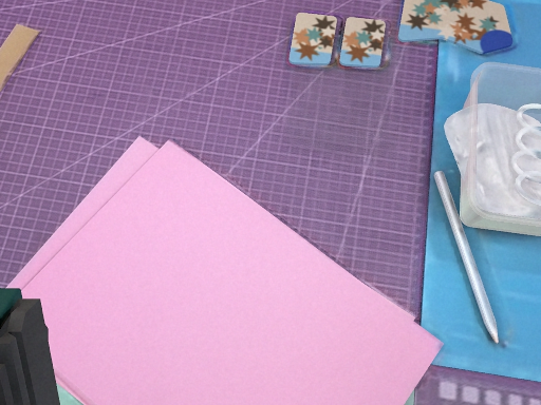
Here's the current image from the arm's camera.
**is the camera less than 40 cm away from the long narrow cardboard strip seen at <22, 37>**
No.

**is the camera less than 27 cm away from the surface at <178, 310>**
No.

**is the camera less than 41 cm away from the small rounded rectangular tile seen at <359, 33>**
No.

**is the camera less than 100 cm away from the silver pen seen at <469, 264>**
Yes.

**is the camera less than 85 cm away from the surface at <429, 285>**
Yes.

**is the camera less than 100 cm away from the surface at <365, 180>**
Yes.

